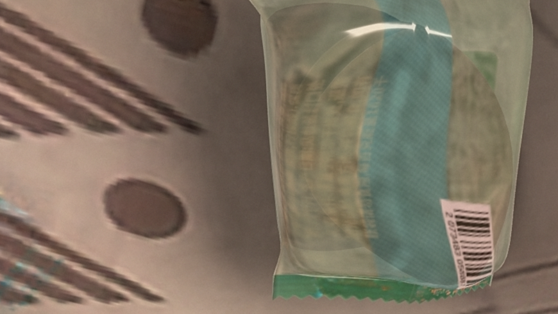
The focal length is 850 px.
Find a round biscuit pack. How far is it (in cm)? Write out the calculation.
Location: (437, 74)
Edge pixels: (267, 115), (523, 121)
Apparent size = √((523 - 267)² + (121 - 115)²) = 256 px
Actual size ≈ 4.7 cm
Depth = focal length × actual size / apparent size = 850 × 4.7 / 256 = 15.6 cm
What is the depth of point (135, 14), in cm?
16.4
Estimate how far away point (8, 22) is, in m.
0.17
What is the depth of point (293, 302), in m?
0.19
